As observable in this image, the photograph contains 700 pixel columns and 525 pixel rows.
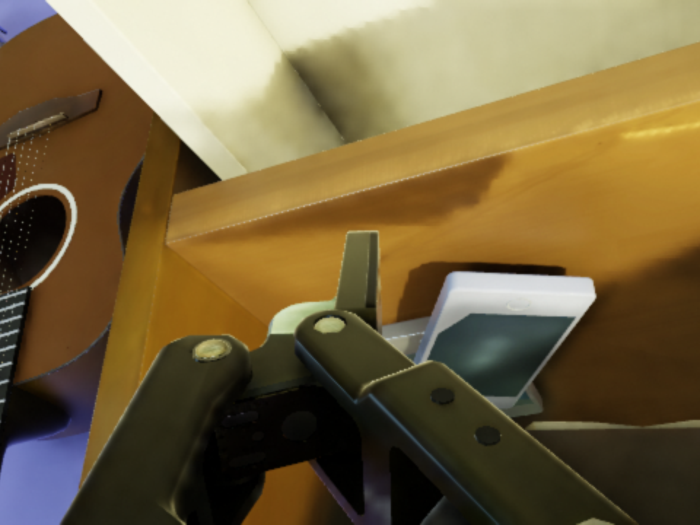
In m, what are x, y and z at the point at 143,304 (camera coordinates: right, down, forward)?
(-0.066, 0.013, 0.242)

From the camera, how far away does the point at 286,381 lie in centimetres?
11.4

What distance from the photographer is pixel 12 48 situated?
2.935 ft

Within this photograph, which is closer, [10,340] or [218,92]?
[218,92]

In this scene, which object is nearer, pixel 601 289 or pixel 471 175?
pixel 471 175

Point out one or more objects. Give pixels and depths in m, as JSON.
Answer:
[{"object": "white phone", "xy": [512, 325], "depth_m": 0.268}]

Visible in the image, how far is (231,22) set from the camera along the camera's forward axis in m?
0.292

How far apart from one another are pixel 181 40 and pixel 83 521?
20.1 centimetres

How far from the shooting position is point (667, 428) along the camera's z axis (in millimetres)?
96

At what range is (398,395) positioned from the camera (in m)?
0.093

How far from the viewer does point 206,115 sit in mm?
258

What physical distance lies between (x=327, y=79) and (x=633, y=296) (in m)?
0.169

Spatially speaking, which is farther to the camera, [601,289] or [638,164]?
[601,289]

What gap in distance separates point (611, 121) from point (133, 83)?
0.147m

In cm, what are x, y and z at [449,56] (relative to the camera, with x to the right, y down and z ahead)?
(4.5, -9.3, 33.3)

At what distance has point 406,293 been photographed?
0.920ft

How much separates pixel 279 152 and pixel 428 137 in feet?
0.318

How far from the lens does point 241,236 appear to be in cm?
24.9
